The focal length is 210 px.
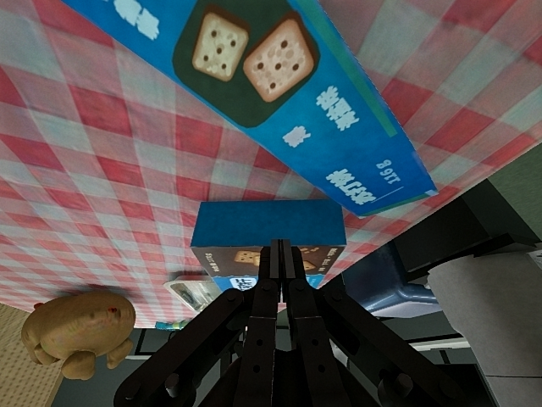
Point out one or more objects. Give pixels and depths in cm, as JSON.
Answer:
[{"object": "yellow green rod", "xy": [158, 326], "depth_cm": 74.8}, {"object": "brown plush toy", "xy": [111, 326], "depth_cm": 39.8}, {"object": "blue cookie pack", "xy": [248, 54], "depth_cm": 7.7}]

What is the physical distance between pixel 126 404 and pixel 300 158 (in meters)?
0.122

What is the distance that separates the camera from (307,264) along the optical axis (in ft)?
0.707

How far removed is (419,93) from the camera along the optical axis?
13.3 centimetres

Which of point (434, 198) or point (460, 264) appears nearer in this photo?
point (434, 198)

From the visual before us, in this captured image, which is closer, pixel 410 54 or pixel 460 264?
pixel 410 54

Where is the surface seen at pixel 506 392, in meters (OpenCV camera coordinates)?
(0.286, 0.229, 0.259)

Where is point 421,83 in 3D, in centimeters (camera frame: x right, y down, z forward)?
(9.1, -7.2, 12.8)

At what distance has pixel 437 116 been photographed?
0.478ft

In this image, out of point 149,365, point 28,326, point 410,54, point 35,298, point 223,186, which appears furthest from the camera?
point 35,298

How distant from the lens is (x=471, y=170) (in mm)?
186

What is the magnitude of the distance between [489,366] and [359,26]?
42.3 centimetres

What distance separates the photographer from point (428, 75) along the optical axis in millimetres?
125

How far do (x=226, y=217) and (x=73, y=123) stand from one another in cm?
12.8

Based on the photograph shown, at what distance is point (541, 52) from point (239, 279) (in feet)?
0.950

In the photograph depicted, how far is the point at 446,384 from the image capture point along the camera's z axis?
0.076 m

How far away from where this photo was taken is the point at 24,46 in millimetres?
111

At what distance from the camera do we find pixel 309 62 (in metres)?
0.079
